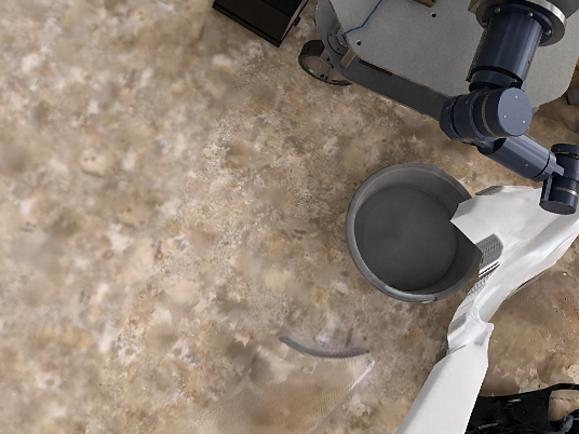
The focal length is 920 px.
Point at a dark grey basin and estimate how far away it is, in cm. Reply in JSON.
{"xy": [400, 216], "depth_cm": 240.4}
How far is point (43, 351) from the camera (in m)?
2.238
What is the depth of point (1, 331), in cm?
224.0
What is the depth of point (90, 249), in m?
2.312
